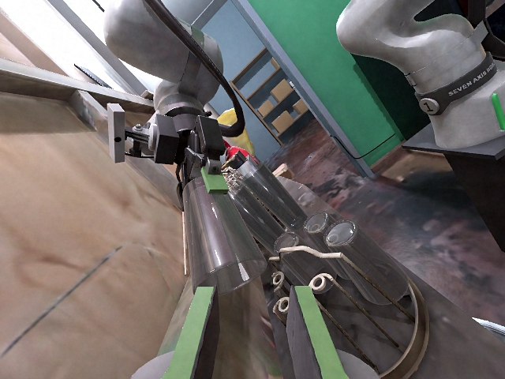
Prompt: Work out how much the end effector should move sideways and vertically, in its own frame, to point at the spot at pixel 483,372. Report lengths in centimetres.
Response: 24.1 right, then 15.9 down

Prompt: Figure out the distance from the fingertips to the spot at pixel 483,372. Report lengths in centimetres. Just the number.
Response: 30.3

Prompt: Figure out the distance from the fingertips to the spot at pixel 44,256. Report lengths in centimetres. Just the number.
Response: 38.8

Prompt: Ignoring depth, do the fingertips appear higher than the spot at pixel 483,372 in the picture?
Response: yes

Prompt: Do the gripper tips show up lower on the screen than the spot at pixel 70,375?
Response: no

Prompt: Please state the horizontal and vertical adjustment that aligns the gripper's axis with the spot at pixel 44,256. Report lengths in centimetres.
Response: 31.7 left, then 9.2 down

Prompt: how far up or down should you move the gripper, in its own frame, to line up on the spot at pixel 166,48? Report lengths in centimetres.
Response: 21.5 up

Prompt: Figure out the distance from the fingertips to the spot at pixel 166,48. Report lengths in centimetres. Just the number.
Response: 36.4

